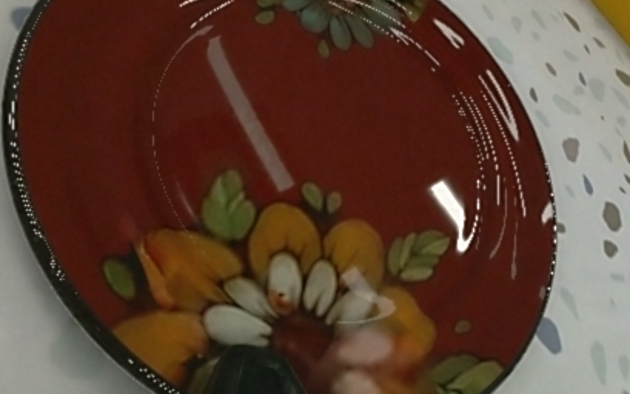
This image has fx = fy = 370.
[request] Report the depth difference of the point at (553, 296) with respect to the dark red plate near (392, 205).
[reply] 0.9 inches behind.
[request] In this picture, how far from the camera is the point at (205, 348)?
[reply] Roughly 3.2 inches from the viewpoint.
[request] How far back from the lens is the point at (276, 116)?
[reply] It's about 4.5 inches away.
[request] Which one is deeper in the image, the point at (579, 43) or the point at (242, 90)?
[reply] That would be the point at (579, 43).
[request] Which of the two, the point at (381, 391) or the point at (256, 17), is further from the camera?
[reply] The point at (256, 17), I'd say.
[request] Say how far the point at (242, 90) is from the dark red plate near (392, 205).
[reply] ~2.3 inches
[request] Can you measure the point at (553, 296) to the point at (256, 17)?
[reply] 6.1 inches or so.
